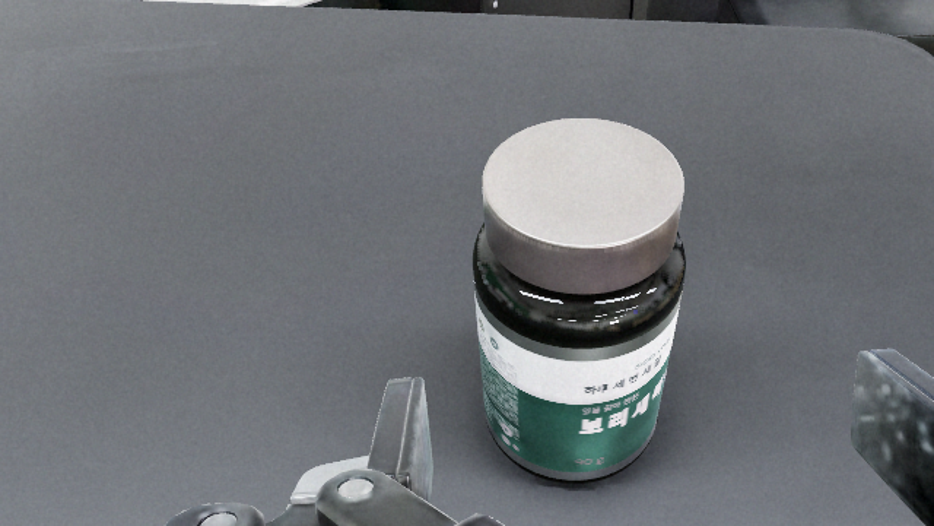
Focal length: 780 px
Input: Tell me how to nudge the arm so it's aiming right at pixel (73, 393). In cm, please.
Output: left by 19.5 centimetres, then down by 6.8 centimetres
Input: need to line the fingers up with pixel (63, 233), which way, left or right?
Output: left
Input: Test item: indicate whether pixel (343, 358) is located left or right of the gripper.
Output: left
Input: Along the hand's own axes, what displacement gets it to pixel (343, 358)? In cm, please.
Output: left by 8.6 centimetres, then down by 5.6 centimetres, then forward by 14.2 centimetres
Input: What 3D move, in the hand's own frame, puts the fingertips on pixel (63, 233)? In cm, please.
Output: left by 23.5 centimetres, then down by 2.2 centimetres, then forward by 21.9 centimetres
